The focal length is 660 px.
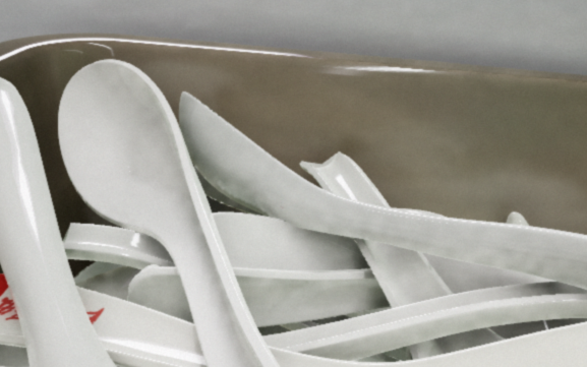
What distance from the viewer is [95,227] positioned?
0.567ft

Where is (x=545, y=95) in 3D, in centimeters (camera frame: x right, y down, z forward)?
(9.2, -3.2, 22.9)

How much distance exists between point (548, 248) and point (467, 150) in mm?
115

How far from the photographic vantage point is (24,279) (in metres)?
0.133

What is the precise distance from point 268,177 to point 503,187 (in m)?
0.106

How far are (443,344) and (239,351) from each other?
4.9 cm

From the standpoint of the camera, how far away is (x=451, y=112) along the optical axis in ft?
0.765

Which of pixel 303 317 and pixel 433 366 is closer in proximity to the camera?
pixel 433 366

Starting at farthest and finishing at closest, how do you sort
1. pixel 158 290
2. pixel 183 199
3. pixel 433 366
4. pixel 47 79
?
pixel 47 79, pixel 183 199, pixel 158 290, pixel 433 366

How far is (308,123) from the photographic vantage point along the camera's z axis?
23.7 cm

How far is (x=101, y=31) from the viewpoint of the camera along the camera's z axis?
0.261m

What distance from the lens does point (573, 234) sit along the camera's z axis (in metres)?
0.121

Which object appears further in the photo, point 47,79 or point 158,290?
point 47,79

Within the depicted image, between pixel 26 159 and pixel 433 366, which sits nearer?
pixel 433 366

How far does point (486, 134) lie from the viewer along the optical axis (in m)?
0.234

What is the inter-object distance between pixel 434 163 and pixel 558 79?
54mm

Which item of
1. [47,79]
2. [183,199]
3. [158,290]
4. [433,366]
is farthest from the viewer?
[47,79]

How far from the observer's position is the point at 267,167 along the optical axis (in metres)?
0.172

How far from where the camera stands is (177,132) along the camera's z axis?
168 mm

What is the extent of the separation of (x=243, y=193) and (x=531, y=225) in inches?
4.64

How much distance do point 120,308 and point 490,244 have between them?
2.98 inches

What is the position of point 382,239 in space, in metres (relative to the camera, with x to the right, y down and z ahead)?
(0.021, 0.013, 0.153)

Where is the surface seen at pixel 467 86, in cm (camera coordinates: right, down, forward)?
(6.3, -3.5, 23.1)
